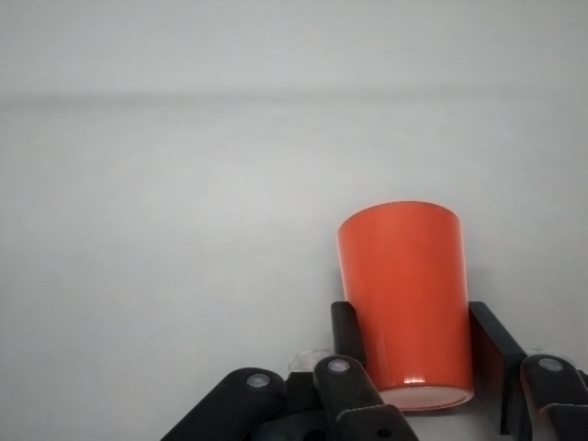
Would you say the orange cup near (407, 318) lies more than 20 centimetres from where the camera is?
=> no
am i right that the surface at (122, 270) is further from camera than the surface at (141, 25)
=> no
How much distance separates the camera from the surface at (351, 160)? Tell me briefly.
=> I'd estimate 24 centimetres.
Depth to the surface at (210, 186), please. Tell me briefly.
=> Maybe 23 centimetres.
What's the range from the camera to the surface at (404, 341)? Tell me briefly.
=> Around 14 centimetres.
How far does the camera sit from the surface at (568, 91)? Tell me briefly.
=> Maybe 26 centimetres.
